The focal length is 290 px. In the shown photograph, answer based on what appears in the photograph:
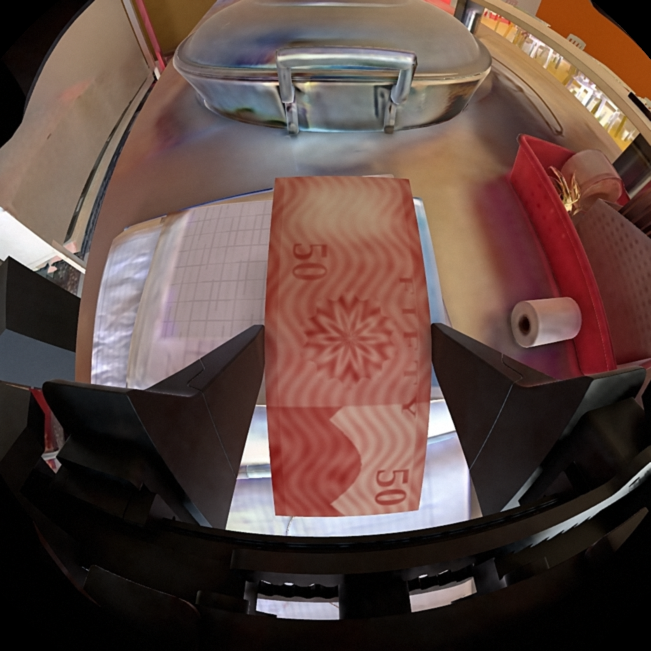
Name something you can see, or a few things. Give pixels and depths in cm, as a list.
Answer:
- large silver pot (386, 103): 23.5 cm
- white paper roll (563, 311): 17.8 cm
- red banknote (363, 417): 10.8 cm

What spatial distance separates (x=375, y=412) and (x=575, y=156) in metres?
0.37

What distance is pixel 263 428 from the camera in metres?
0.16

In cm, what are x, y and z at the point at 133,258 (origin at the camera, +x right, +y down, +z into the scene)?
(-15.7, -5.5, 19.8)

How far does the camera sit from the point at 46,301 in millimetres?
326

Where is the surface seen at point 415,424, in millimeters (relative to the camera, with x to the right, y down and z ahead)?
(36, 40, 108)

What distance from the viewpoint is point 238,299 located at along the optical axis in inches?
7.01

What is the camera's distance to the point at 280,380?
0.11 meters

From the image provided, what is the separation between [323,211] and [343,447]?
0.328 feet

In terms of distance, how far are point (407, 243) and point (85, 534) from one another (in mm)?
141

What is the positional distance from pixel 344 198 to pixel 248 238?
9.5cm

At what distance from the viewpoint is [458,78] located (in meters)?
0.21

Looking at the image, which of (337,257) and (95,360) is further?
(95,360)

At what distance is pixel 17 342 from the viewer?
248mm

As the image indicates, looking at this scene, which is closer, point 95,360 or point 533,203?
point 95,360

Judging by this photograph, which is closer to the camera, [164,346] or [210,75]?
[164,346]

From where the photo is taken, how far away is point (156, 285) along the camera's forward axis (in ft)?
0.60

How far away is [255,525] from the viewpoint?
0.526 ft
